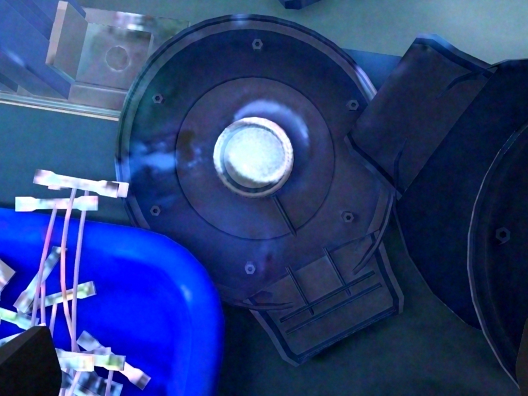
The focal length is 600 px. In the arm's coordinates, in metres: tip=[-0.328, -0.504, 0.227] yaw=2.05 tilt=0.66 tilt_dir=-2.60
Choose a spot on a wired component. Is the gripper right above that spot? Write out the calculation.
Wired component: at (76, 272)
Where the gripper would land: (302, 313)
Offset right in the image ≈ -0.086 m
Offset up in the image ≈ 0.017 m
Image right, in the arm's axes = (cos(yaw), sin(yaw)) = (cos(2.05), sin(2.05)) = (-0.461, 0.887)
Image up, in the arm's axes = (-sin(yaw), cos(yaw)) = (-0.887, -0.461)
Move = offset right × image right + offset up × image up = -0.086 × (-0.461, 0.887) + 0.017 × (-0.887, -0.461) = (0.025, -0.084) m
Goal = tip + move = (-0.328, -0.504) + (0.025, -0.084) = (-0.303, -0.588) m
Distance to move = √(0.025² + (-0.084)²) = 0.088 m
Lined up (within 0.02 m)? 0.088 ≥ 0.02, so no
